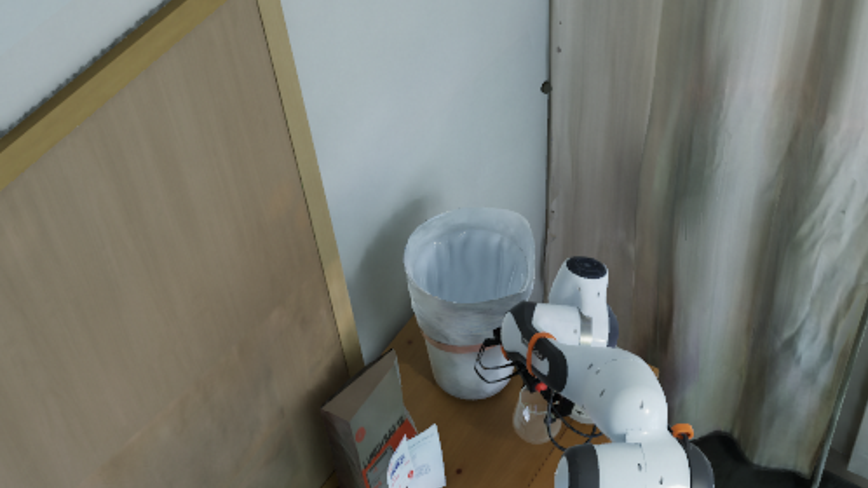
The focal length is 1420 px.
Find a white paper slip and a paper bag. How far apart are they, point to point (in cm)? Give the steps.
White paper slip: at (434, 480), depth ≈ 255.5 cm
Paper bag: at (380, 448), depth ≈ 241.7 cm
Gap across the image ≈ 11.2 cm
Depth gap = 255.5 - 241.7 = 13.8 cm
Total distance = √(gap across the image² + depth gap²) = √(11.2² + 13.8²) = 17.8 cm
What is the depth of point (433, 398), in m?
2.70
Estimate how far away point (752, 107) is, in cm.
285.3
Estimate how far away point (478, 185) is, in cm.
295.9
